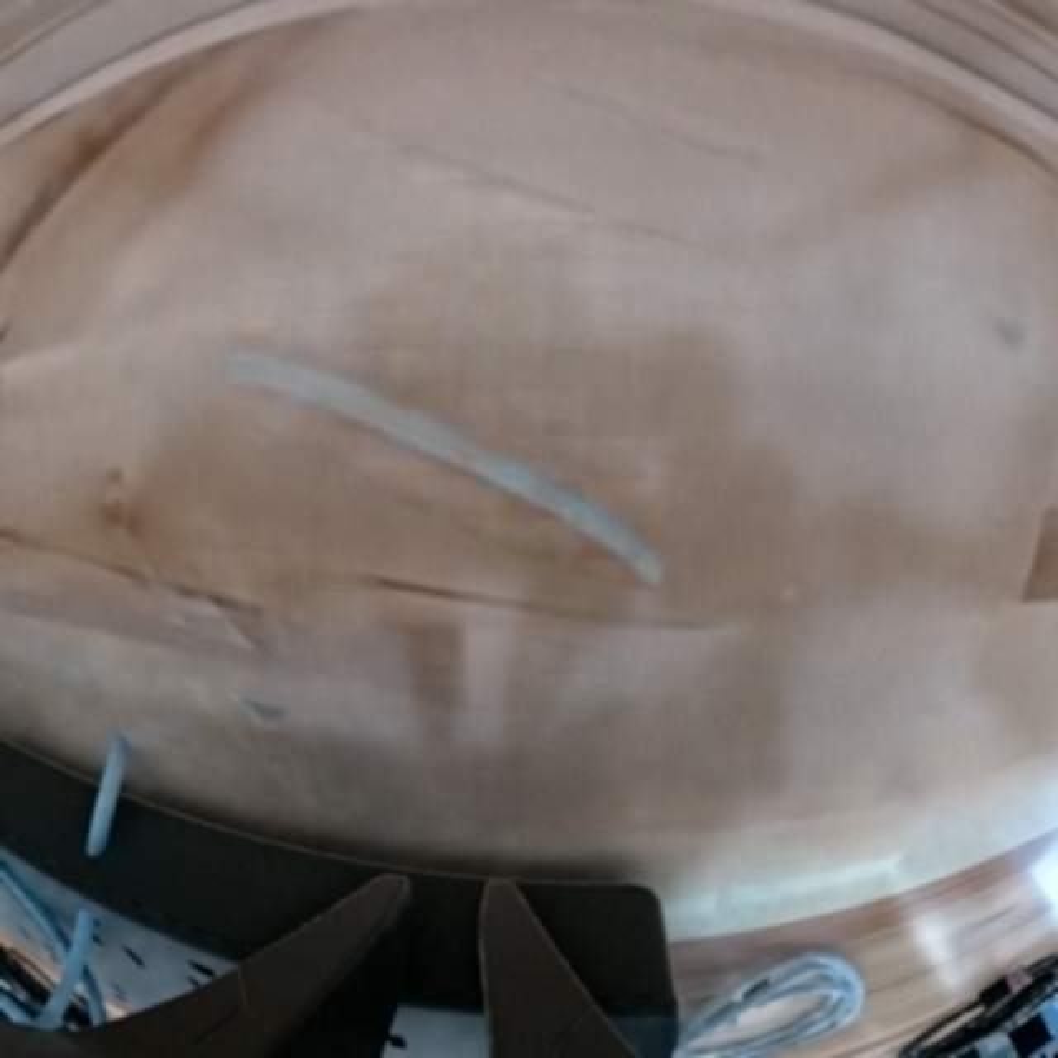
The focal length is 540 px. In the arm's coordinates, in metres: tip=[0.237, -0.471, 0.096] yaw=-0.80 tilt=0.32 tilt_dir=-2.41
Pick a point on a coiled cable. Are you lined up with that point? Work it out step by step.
Coiled cable: at (698, 1020)
Spot straight below the gripper: (461, 825)
Gap right in the image ~ 0.058 m
Gap up in the image ~ -0.073 m
Image right, in the arm's axes = (cos(yaw), sin(yaw)) = (cos(-0.80), sin(-0.80)) = (0.697, -0.717)
Image up, in the arm's axes = (-sin(yaw), cos(yaw)) = (0.717, 0.697)
Move = gap right * image right + gap up * image up = 0.058 * (0.697, -0.717) + (-0.073) * (0.717, 0.697) = (-0.012, -0.092) m
New position = tip + move = (0.237, -0.471) + (-0.012, -0.092) = (0.225, -0.563) m
Length of the move = sqrt((-0.012)**2 + (-0.092)**2) = 0.093 m
Lined up (within 0.02 m)? 0.093 >= 0.02, so no
